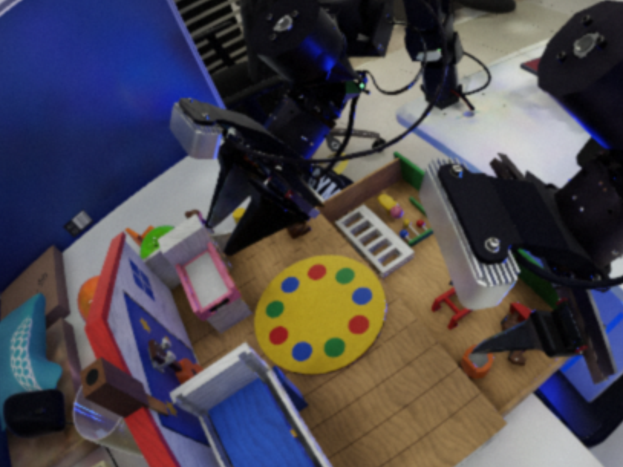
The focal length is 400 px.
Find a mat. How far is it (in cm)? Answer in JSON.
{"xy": [311, 334], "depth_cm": 37.2}
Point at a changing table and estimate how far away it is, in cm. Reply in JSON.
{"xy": [212, 280], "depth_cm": 38.2}
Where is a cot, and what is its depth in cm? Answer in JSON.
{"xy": [274, 464], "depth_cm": 23.7}
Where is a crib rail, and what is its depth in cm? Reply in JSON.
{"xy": [384, 233], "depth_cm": 46.9}
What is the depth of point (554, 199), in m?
0.21
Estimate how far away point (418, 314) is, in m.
0.41
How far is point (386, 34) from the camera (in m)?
0.31
